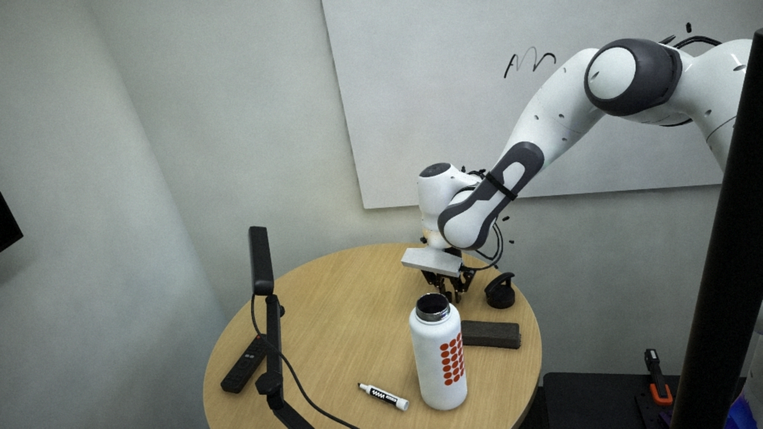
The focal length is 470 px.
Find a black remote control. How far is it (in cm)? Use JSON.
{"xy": [259, 349], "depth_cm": 108.8}
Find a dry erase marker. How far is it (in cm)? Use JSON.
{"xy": [372, 390], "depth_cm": 94.5}
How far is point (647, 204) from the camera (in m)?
1.268
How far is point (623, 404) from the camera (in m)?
0.840
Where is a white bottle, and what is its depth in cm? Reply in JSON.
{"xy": [439, 326], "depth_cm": 80.4}
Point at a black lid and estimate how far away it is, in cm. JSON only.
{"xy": [496, 300], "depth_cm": 110.9}
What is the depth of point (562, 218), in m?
1.328
